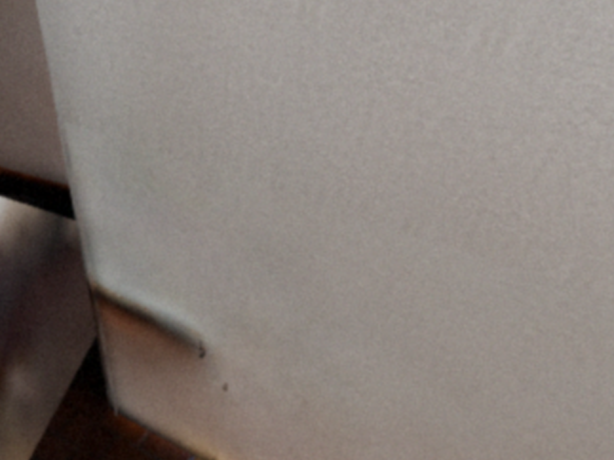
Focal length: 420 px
The camera is separated from point x=314, y=19 by 83.8 centimetres.
From the camera, point x=377, y=341 is more distant than point x=576, y=37 by 51.1 centimetres.
In the comparison between point x=400, y=364 and point x=512, y=71, the closer to the camera is point x=512, y=71.
As the crow flies, point x=314, y=19 to point x=512, y=71 is 36.7 centimetres.
